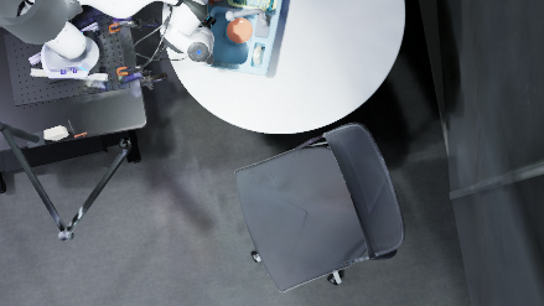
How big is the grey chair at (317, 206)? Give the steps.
Real size ≈ 51.7 cm
Endpoints: (293, 148), (343, 268)
Size in the image = √((343 − 293)² + (268 − 148)²) = 130 px
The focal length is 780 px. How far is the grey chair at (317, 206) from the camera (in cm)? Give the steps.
Depth = focal length × real size / size in the image = 780 × 51.7 / 130 = 310.2 cm
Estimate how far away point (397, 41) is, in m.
2.879
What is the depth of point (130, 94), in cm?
298.4
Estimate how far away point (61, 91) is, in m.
3.009
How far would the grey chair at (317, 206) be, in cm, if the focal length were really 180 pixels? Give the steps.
Depth = focal length × real size / size in the image = 180 × 51.7 / 130 = 71.6 cm
